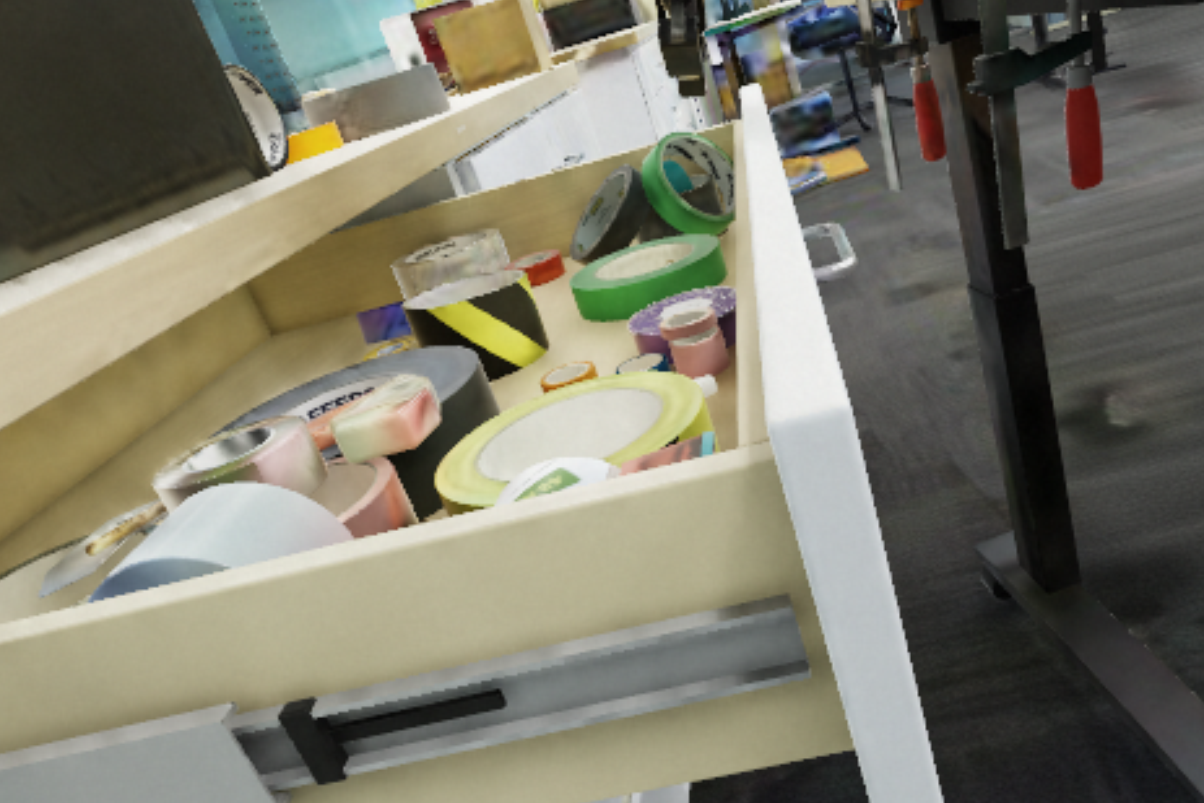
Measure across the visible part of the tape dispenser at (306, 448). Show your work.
Actual size ~ 16.5 cm
Edges: (99, 527), (439, 398)
Size in pixels = sqrt((439 - 99)**2 + (527 - 398)**2) = 364 px
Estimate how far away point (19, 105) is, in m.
0.494
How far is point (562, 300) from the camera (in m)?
0.787
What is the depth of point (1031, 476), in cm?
121.0
